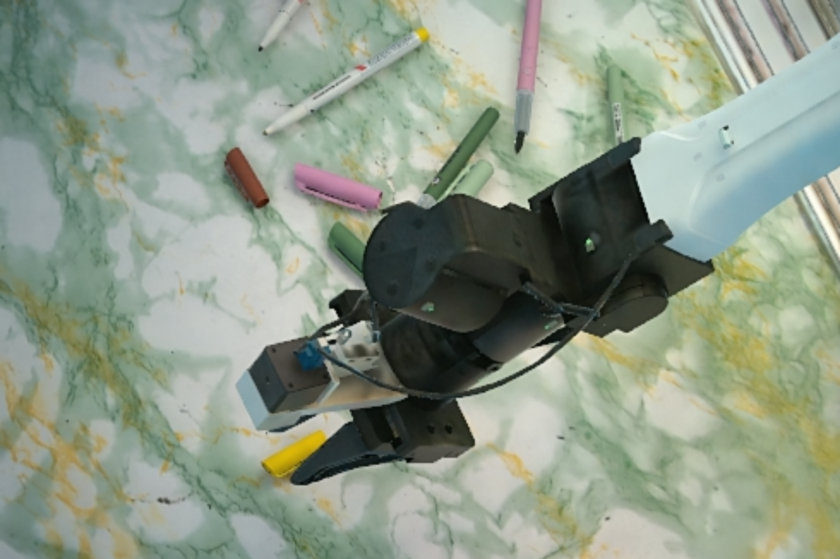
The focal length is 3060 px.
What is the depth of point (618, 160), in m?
1.642
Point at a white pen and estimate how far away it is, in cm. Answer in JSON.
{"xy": [396, 48], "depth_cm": 199.9}
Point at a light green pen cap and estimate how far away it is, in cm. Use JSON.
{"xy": [482, 170], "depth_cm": 196.2}
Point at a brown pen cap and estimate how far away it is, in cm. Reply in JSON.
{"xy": [235, 162], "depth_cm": 195.1}
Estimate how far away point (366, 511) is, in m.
1.868
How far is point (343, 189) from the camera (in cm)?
194.8
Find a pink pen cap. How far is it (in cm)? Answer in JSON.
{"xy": [343, 187], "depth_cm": 194.8}
